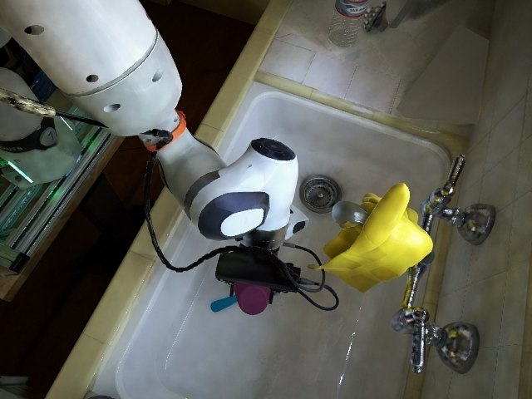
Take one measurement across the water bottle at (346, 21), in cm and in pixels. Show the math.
Physical size ≈ 6.9 cm
Opposite edges: (331, 18), (360, 25)
Apparent size = √((360 − 331)² + (25 − 18)²) = 30 px
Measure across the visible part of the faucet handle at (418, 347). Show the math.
Physical size ≈ 8.3 cm
Opposite edges: (417, 374), (421, 306)
Apparent size = √((421 − 417)² + (374 − 306)²) = 68 px
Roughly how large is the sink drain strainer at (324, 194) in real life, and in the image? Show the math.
Physical size ≈ 7.8 cm
Opposite edges: (305, 194), (335, 194)
Apparent size = 335 − 305 = 30 px
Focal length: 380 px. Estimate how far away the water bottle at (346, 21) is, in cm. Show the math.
Distance from the camera = focal length × physical size / apparent size = 380 × 6.9 / 30 = 87.4 cm
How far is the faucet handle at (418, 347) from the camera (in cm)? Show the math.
Distance from the camera = focal length × physical size / apparent size = 380 × 8.3 / 68 = 46.4 cm
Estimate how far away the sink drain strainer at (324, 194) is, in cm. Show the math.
Distance from the camera = focal length × physical size / apparent size = 380 × 7.8 / 30 = 98.8 cm
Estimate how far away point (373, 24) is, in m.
0.963
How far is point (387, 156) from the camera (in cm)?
97.1
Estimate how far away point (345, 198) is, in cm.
98.8
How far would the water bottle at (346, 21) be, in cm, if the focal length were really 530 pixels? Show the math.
Distance from the camera = focal length × physical size / apparent size = 530 × 6.9 / 30 = 121.9 cm
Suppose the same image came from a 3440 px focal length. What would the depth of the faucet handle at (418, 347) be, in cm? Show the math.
Distance from the camera = focal length × physical size / apparent size = 3440 × 8.3 / 68 = 419.9 cm
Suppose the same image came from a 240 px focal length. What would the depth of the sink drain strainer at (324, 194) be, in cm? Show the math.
Distance from the camera = focal length × physical size / apparent size = 240 × 7.8 / 30 = 62.4 cm
